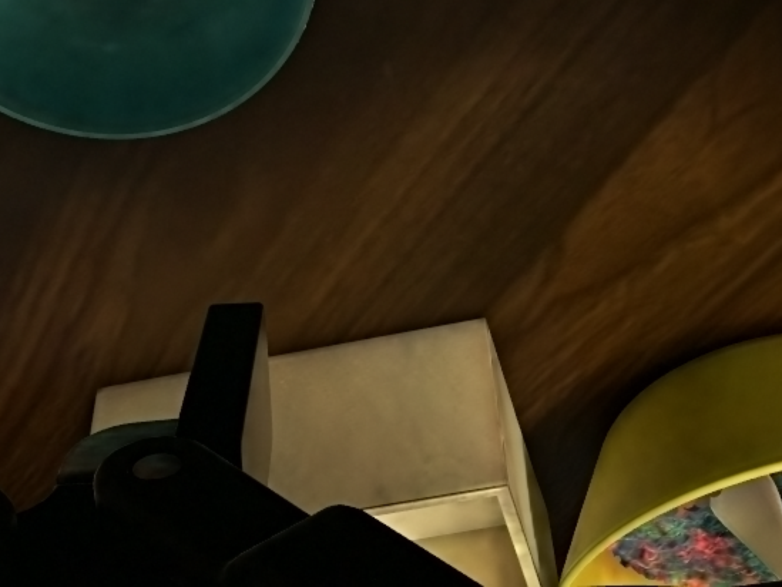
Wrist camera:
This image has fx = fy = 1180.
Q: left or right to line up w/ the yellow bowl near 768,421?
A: right
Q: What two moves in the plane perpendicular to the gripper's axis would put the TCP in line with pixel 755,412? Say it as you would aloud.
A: right eighty-seven millimetres; down one hundred one millimetres
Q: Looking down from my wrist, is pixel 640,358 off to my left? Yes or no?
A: no
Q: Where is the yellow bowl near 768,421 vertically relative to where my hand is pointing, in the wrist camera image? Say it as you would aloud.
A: down one hundred one millimetres
